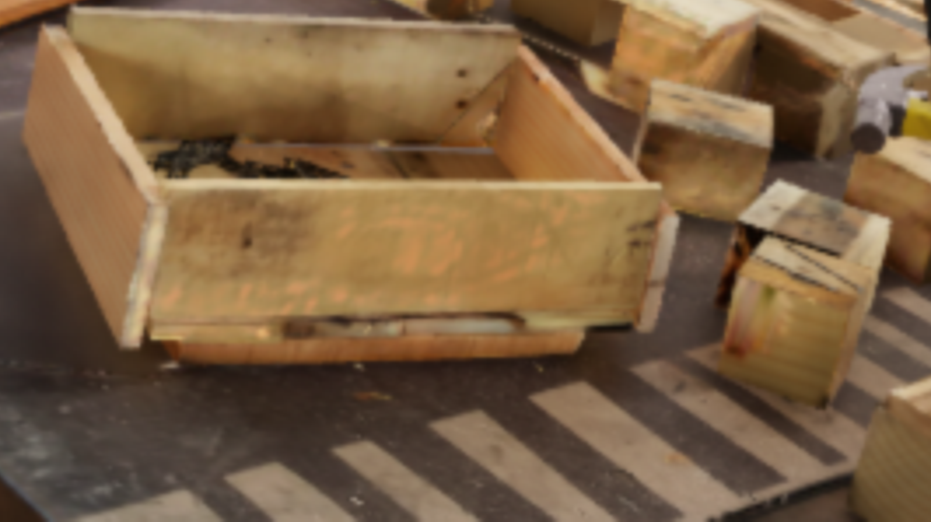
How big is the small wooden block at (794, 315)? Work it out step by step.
Actual span ≈ 10.1 cm
Opposite edges: (771, 391), (815, 250)
Span in the image = √((815 - 771)² + (391 - 250)²) = 148 px
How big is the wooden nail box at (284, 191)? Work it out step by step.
Actual span ≈ 40.0 cm
Opposite edges: (42, 181), (671, 208)
Span in the image = √((671 - 42)² + (208 - 181)²) = 630 px
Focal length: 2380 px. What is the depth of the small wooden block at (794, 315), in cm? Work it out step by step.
Distance = focal length · actual span / span in the image = 2380 · 10.1 / 148 = 162.4 cm
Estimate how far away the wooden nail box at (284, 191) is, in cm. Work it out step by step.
Distance = focal length · actual span / span in the image = 2380 · 40.0 / 630 = 151.1 cm
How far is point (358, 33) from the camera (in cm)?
164.8
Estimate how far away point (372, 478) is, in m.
1.329
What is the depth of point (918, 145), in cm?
180.3
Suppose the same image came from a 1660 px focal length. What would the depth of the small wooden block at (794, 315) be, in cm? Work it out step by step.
Distance = focal length · actual span / span in the image = 1660 · 10.1 / 148 = 113.3 cm
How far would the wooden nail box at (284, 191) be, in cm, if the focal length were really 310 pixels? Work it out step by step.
Distance = focal length · actual span / span in the image = 310 · 40.0 / 630 = 19.7 cm
